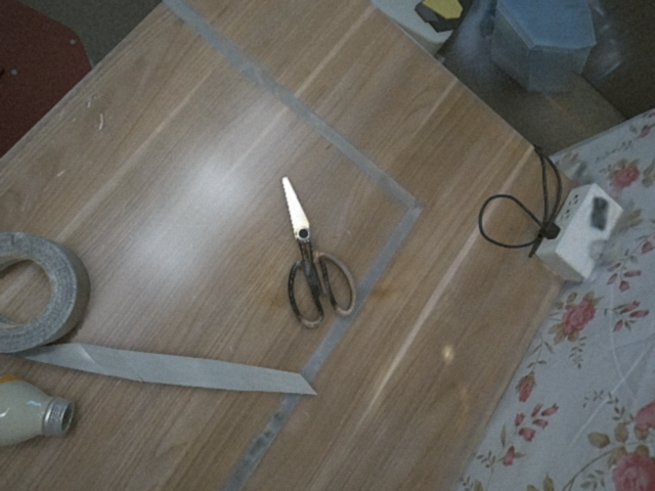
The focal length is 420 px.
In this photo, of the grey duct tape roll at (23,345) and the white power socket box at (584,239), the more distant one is the white power socket box.
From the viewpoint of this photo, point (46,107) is 1029 millimetres away.
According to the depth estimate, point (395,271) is 612 millimetres from the camera.
